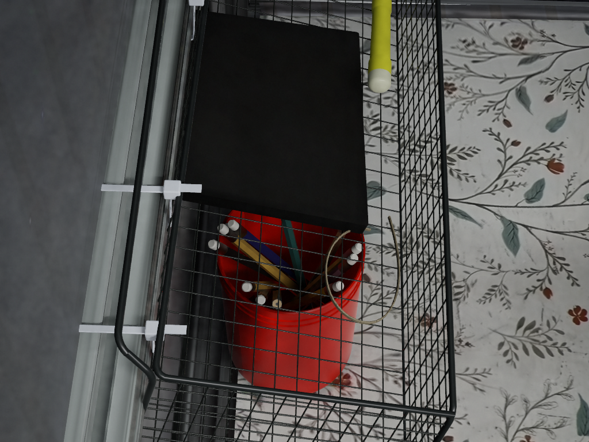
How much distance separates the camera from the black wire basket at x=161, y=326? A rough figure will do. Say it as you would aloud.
Eighteen inches
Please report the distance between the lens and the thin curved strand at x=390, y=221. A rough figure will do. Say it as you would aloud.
Twenty-five inches
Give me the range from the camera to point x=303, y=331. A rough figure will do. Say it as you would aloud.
Thirty inches
